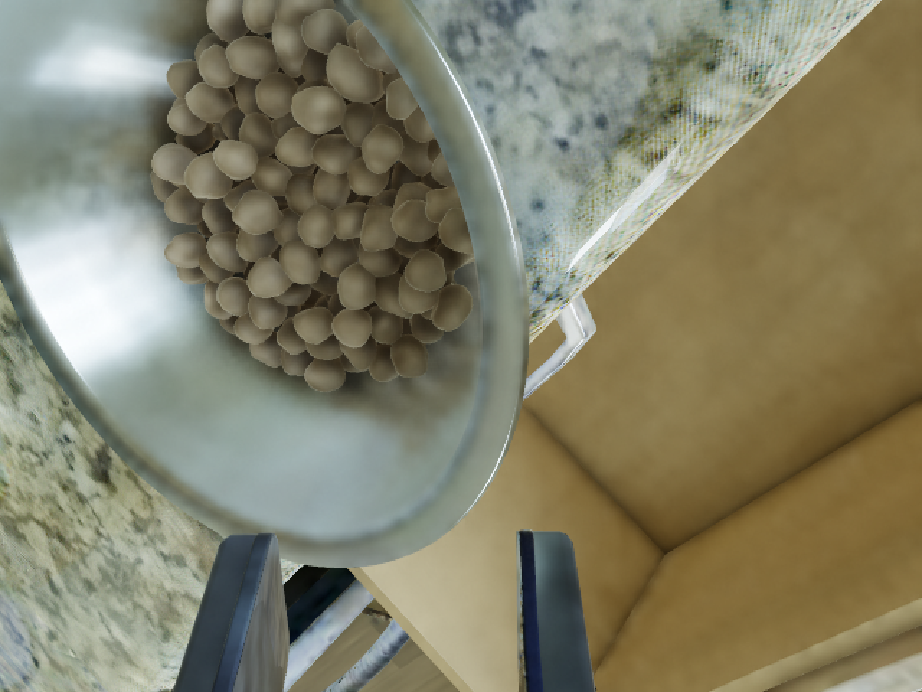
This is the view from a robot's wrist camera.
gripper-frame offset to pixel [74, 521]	left 14.4 cm, then down 15.5 cm, then forward 18.7 cm
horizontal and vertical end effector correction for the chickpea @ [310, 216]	left 2.4 cm, then up 1.0 cm
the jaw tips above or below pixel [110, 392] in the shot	below
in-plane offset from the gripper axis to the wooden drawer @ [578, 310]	right 4.9 cm, then down 6.8 cm
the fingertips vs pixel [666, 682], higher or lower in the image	higher
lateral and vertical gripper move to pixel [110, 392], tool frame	left 7.7 cm, then down 3.7 cm
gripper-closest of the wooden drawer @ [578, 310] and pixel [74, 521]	the wooden drawer @ [578, 310]
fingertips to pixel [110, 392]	13.1 cm
